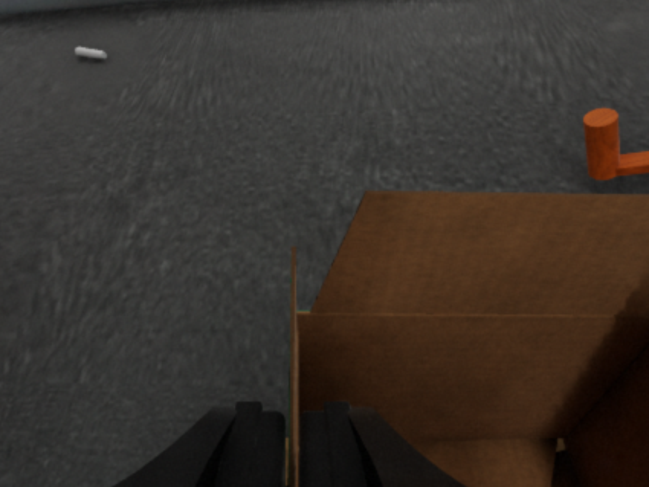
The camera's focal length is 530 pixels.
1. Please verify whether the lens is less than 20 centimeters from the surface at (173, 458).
yes
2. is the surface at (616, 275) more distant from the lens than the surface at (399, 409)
no
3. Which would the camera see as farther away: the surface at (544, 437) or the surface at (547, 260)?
surface at (544, 437)
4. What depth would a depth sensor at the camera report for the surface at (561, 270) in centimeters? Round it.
18
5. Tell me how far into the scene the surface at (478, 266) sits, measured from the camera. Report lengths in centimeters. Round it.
18
